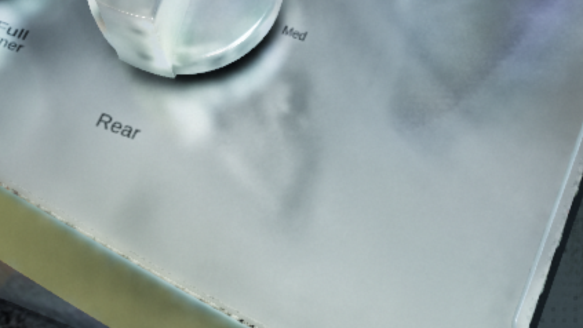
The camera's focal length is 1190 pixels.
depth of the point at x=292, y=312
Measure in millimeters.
approximately 286 mm
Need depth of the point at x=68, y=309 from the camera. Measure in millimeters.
approximately 423 mm
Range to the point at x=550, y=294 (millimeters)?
approximately 286 mm
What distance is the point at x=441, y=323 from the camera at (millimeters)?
approximately 282 mm
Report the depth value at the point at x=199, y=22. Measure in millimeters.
approximately 301 mm
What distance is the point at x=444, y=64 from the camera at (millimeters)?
approximately 309 mm
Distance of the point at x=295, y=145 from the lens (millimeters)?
approximately 303 mm
